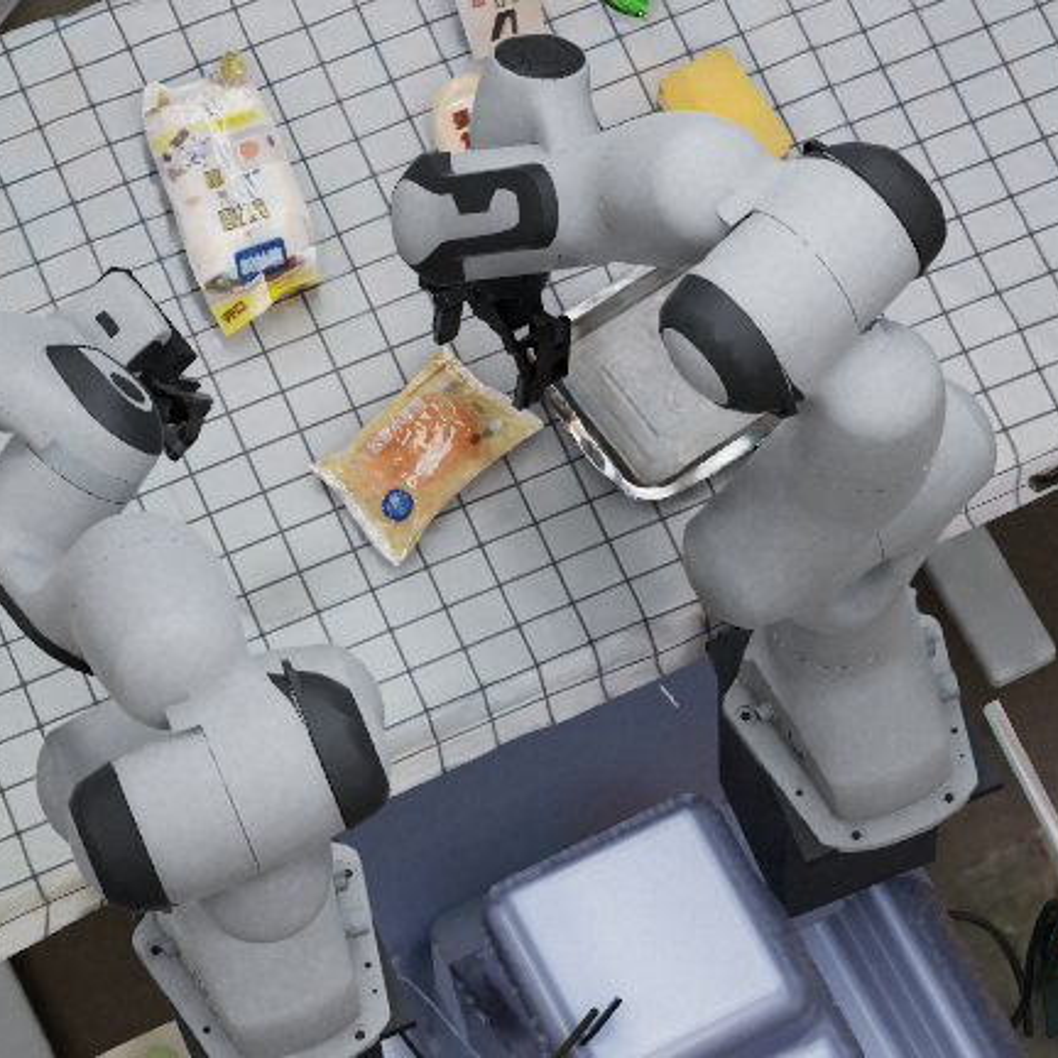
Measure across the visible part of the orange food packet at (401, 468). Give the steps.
True size ≈ 15.5 cm
Edges: (353, 515), (488, 387)
Apparent size = √((488 − 353)² + (515 − 387)²) = 186 px
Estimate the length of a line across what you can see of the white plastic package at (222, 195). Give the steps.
True size ≈ 10.3 cm
Edges: (174, 214), (291, 169)
Apparent size = √((291 − 174)² + (214 − 169)²) = 125 px
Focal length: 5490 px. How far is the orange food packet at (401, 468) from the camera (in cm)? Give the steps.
Depth = focal length × true size ÷ apparent size = 5490 × 15.5 ÷ 186 = 457.5 cm
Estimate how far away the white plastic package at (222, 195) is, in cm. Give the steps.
Depth = focal length × true size ÷ apparent size = 5490 × 10.3 ÷ 125 = 452.4 cm
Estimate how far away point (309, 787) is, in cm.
362.5
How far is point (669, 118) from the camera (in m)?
3.827
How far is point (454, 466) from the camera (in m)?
4.424
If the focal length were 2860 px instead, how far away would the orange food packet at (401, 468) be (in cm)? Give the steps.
Depth = focal length × true size ÷ apparent size = 2860 × 15.5 ÷ 186 = 238.3 cm
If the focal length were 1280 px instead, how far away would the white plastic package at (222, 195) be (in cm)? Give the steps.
Depth = focal length × true size ÷ apparent size = 1280 × 10.3 ÷ 125 = 105.5 cm
